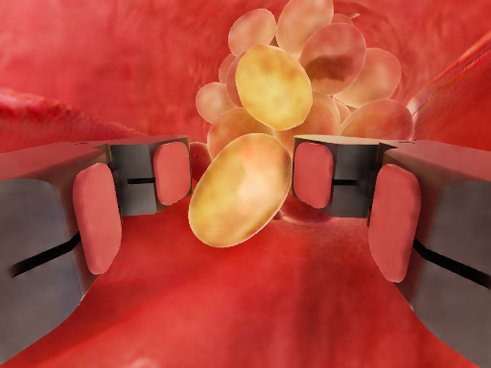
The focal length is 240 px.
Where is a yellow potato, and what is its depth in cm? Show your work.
Position in the image: (269, 102)
Edge pixels: (242, 56), (304, 118)
Size in pixels = √((304 − 242)² + (118 − 56)²) = 88 px
Actual size ≈ 6.4 cm
Depth = focal length × actual size ÷ size in pixels = 240 × 6.4 ÷ 88 = 17.5 cm
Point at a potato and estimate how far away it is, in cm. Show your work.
Position in the image: (254, 197)
Edge pixels: (195, 235), (284, 146)
Size in pixels = √((284 − 195)² + (235 − 146)²) = 126 px
Actual size ≈ 8.3 cm
Depth = focal length × actual size ÷ size in pixels = 240 × 8.3 ÷ 126 = 15.8 cm
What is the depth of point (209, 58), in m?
0.257
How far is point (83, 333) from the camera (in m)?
0.112
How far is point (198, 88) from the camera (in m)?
0.264
